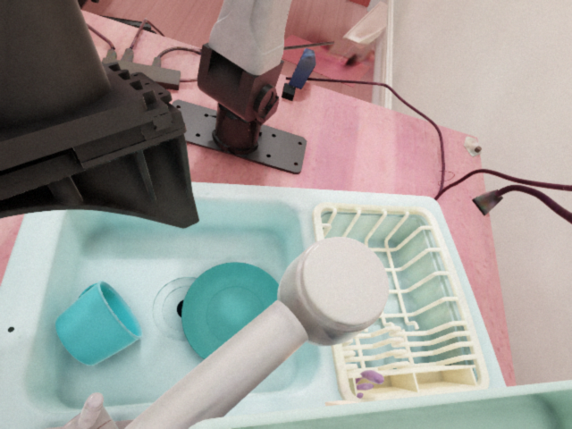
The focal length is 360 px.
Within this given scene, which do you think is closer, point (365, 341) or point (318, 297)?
point (318, 297)

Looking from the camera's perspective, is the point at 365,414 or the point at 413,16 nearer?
the point at 365,414

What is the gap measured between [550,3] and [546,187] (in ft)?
2.004

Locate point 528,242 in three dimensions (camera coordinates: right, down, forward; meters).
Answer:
(0.406, 0.047, 0.602)

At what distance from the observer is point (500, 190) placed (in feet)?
1.756

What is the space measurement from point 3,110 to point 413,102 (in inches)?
52.44

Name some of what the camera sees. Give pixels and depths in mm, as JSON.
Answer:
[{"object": "blue cup", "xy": [101, 331], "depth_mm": 262}, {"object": "toy faucet", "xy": [312, 290], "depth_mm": 123}, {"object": "cream dish rack", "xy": [398, 383], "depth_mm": 310}]

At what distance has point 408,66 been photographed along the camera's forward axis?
1.445 metres

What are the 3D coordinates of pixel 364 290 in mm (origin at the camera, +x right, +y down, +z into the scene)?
(28, 27, 127)

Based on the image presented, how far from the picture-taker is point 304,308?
125mm

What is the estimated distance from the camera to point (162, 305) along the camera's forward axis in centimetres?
33.2

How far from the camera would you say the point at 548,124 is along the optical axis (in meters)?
0.632

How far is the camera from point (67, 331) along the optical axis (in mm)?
260

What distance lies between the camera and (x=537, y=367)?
523mm

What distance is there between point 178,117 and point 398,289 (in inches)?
11.89

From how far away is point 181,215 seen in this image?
0.235 m

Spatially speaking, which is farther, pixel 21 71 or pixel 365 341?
pixel 365 341

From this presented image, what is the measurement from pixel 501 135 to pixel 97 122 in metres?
0.809
